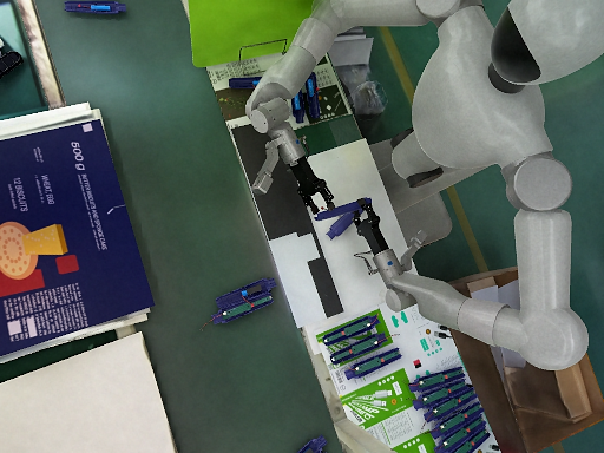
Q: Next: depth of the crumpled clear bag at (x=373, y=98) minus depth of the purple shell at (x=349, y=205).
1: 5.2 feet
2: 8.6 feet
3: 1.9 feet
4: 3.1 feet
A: 4
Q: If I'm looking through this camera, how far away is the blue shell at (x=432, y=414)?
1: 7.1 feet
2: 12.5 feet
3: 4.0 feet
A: 3
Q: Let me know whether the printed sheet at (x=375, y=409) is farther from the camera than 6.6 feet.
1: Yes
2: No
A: 2
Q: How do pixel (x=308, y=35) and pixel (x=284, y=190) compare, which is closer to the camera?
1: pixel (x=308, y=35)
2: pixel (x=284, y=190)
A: 1
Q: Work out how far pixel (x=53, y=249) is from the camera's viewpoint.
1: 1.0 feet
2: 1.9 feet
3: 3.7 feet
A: 3
